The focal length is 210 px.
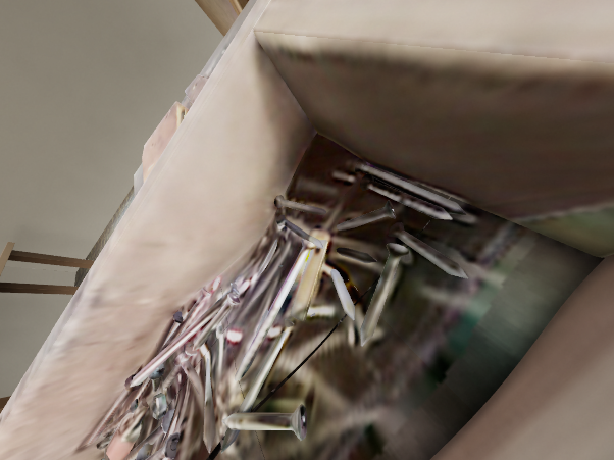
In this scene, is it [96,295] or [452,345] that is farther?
[96,295]

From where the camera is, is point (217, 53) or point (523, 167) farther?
point (217, 53)

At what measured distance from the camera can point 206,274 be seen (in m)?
0.115

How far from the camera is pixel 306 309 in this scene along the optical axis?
0.083 m

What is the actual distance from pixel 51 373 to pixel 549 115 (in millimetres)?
184

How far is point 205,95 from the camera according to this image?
71 mm

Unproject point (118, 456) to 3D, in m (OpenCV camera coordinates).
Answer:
(-0.097, 0.117, 0.104)

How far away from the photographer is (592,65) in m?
0.026

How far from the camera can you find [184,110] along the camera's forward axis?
0.994 ft

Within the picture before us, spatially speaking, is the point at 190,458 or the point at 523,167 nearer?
the point at 523,167

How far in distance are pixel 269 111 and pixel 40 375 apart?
15.3 cm

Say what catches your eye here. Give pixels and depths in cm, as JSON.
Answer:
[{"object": "metal fasteners", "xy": [204, 316], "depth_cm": 10.2}]

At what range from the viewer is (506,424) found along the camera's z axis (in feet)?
0.120

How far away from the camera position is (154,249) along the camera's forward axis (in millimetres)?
88

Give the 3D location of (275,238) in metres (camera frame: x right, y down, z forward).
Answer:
(-0.018, 0.004, 0.117)

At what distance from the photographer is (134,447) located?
0.347ft

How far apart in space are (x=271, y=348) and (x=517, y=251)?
0.086m

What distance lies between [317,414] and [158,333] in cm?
10.6
